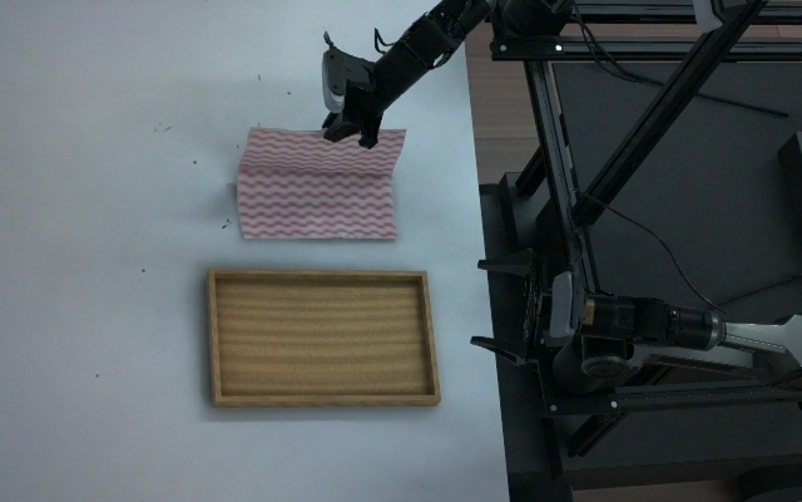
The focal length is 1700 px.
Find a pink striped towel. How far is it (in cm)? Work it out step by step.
Location: (337, 180)
Endpoints: (236, 182), (391, 182)
Size in pixels = 391 - 236 = 155 px
Real size ~ 23.3 cm
Depth = focal length * real size / size in pixels = 1700 * 23.3 / 155 = 255.5 cm
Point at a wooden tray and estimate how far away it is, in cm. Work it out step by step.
Location: (232, 400)
Endpoints: (222, 401), (434, 401)
Size in pixels = 434 - 222 = 212 px
Real size ~ 30.2 cm
Depth = focal length * real size / size in pixels = 1700 * 30.2 / 212 = 242.2 cm
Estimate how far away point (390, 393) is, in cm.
239.4
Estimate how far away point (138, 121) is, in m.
2.489
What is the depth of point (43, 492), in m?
2.221
